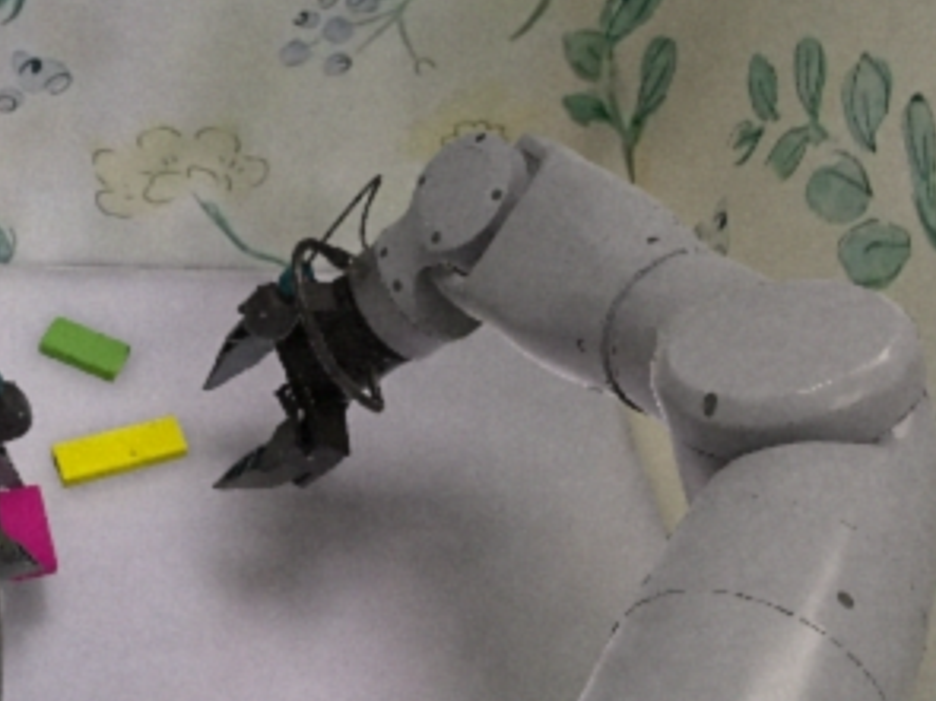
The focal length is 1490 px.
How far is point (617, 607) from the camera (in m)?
1.04
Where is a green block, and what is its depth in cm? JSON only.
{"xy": [74, 350], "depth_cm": 109.2}
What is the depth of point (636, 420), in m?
1.15
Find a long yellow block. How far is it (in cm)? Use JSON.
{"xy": [144, 452], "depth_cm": 104.5}
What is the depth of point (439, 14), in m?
1.02
